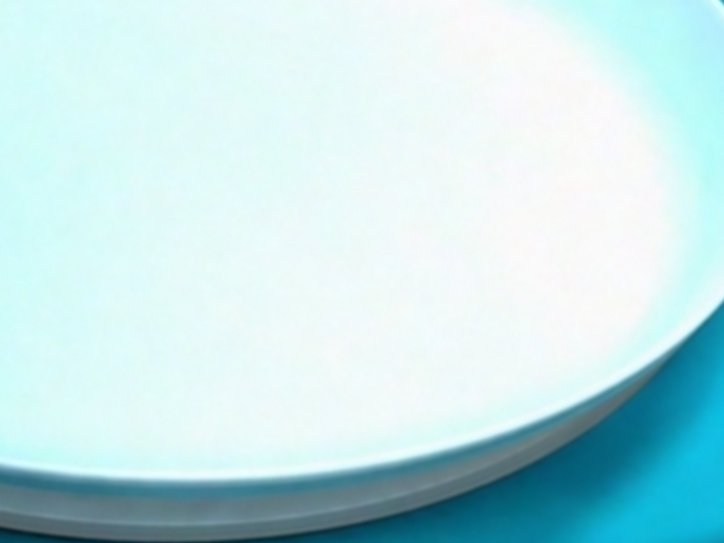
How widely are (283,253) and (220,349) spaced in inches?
0.92

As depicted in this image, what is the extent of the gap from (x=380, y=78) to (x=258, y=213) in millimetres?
44

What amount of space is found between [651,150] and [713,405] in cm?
5.3

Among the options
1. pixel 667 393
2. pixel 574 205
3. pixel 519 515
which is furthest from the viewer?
pixel 574 205

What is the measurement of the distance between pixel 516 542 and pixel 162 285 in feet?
0.203

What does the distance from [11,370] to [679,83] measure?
0.123 metres

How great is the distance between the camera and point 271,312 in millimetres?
275

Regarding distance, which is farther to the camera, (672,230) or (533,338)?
(672,230)

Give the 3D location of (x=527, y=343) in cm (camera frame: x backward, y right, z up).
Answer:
(-27.6, 2.3, -1.0)

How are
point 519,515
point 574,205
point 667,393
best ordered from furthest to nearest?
point 574,205 → point 667,393 → point 519,515

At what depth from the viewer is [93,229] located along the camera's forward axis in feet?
0.936

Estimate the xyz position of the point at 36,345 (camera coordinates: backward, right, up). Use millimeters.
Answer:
(-265, -43, -10)

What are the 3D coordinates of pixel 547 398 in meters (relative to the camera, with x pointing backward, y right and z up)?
(-0.268, 0.025, -0.017)

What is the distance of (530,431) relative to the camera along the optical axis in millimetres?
237

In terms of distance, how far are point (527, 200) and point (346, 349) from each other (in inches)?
1.87

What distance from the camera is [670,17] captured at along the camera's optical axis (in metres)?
0.326

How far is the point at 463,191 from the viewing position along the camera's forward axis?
30.3 cm

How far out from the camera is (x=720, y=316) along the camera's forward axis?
0.298m

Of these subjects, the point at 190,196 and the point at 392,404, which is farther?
the point at 190,196

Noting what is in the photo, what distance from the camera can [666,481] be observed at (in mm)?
268

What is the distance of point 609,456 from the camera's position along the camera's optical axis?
10.64 inches

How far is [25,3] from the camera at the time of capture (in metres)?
0.333

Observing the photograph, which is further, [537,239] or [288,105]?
[288,105]
